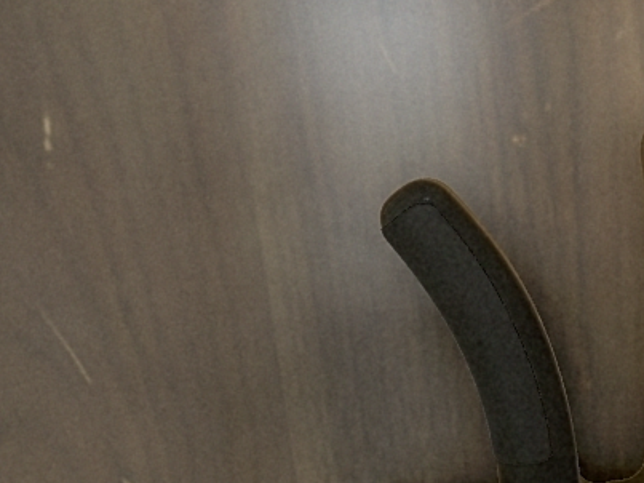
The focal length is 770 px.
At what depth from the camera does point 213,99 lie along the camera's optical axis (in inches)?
7.94

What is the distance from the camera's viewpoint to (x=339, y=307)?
201 millimetres

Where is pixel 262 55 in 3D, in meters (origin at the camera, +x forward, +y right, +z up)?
(0.198, -0.012, 0.044)

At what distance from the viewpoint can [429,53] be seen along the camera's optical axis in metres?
0.188

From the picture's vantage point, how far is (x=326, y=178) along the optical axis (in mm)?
198

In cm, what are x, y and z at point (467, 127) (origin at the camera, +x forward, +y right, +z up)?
(18.8, 3.6, 2.8)

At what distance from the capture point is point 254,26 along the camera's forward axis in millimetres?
197

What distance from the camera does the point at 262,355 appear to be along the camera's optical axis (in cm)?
20.7

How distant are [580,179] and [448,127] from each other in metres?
0.035

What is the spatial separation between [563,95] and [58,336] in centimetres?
14.1

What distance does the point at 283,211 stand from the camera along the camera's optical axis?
20.1cm

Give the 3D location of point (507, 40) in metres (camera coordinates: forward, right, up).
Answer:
(0.184, 0.044, 0.048)

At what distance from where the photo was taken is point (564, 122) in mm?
183

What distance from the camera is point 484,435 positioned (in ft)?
0.642
